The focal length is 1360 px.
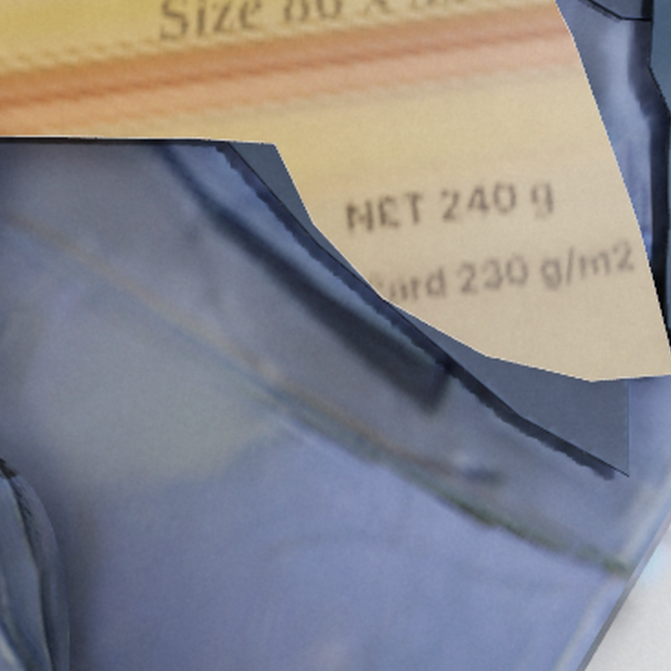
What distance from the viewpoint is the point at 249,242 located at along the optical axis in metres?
0.265

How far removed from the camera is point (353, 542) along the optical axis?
0.262 metres

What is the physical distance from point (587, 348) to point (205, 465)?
0.250 ft

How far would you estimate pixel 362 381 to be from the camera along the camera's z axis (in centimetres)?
26.4

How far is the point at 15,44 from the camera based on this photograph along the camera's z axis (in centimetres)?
26.0

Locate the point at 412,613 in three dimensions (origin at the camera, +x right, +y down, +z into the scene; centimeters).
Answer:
(1.4, 5.3, 26.1)

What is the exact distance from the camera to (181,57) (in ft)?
0.857

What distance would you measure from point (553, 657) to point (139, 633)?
7.8 centimetres

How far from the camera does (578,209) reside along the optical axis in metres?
0.262

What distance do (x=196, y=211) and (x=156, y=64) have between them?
0.029 meters

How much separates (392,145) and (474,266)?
28mm

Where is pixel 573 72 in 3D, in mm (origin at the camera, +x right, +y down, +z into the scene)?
(46, -51, 264)

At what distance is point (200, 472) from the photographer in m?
0.261

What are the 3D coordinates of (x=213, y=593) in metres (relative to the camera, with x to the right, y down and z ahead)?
(-0.023, 0.049, 0.259)

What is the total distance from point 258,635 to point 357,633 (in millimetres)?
19

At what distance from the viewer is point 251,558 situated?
10.25 inches

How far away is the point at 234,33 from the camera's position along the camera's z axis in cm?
26.2

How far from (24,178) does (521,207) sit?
97mm
